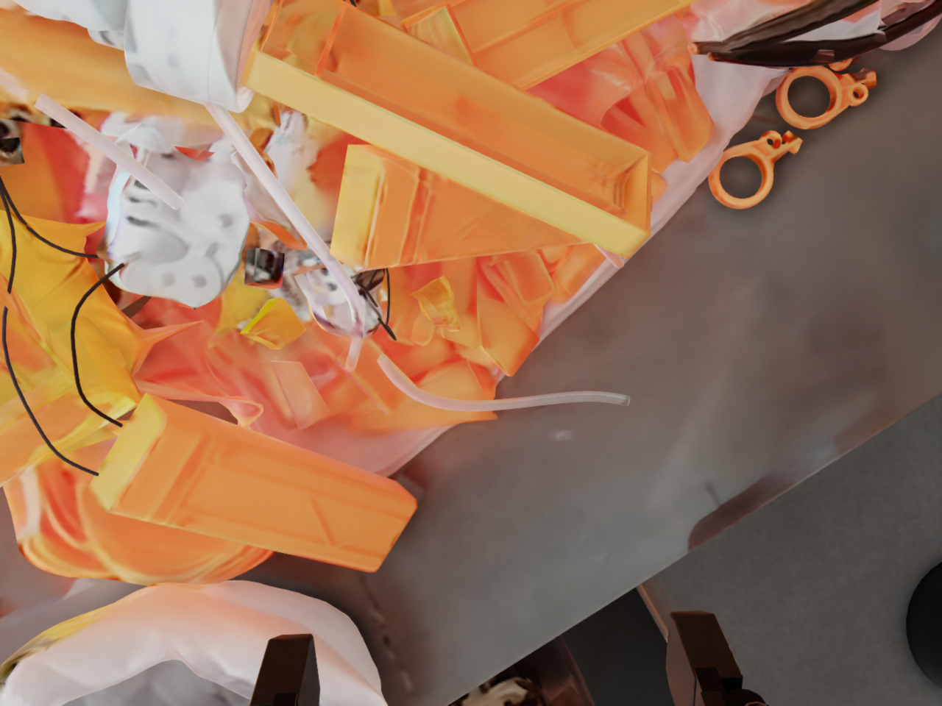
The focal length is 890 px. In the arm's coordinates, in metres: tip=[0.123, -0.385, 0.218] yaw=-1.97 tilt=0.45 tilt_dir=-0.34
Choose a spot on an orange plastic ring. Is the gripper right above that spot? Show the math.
Orange plastic ring: at (841, 96)
Spot straight below the gripper: (491, 521)
Offset right in the picture ≈ 0.141 m
Offset up in the picture ≈ 0.155 m
Picture right, in the arm's axes = (cos(yaw), sin(yaw)) = (cos(-1.97), sin(-1.97)) = (-0.389, -0.921)
Picture up, in the arm's axes = (-sin(yaw), cos(yaw)) = (0.921, -0.389)
Move = offset right * picture right + offset up * picture up = 0.141 * (-0.389, -0.921) + 0.155 * (0.921, -0.389) = (0.088, -0.190) m
Goal = tip + move = (0.123, -0.385) + (0.088, -0.190) = (0.211, -0.575) m
Length of the move = sqrt(0.088^2 + (-0.190)^2) = 0.209 m
Lined up (within 0.02 m)? 0.209 >= 0.02, so no
